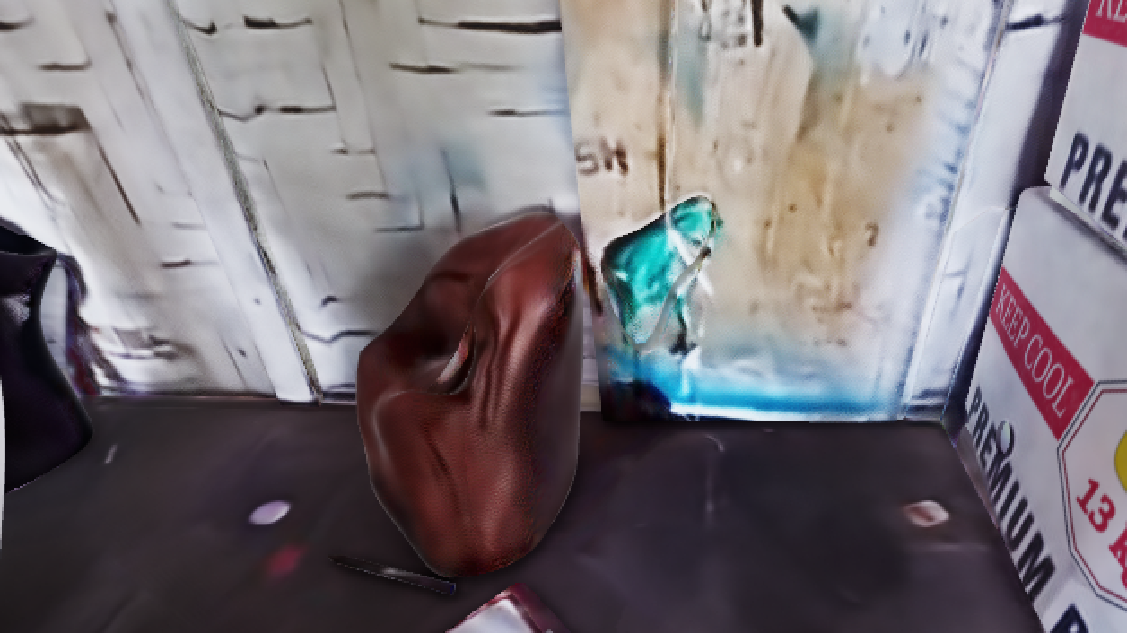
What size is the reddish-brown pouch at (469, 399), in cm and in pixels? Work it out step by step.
Physical size ≈ 28.4 cm
Opposite edges: (469, 234), (469, 577)
Size in the image = 577 - 234 = 343 px
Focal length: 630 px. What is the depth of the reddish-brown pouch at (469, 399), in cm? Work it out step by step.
Distance from the camera = focal length × physical size / size in the image = 630 × 28.4 / 343 = 52.2 cm
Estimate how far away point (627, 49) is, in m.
0.47
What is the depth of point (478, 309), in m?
0.48
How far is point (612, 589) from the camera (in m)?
0.50
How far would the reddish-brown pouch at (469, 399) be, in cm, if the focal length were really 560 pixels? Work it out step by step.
Distance from the camera = focal length × physical size / size in the image = 560 × 28.4 / 343 = 46.4 cm
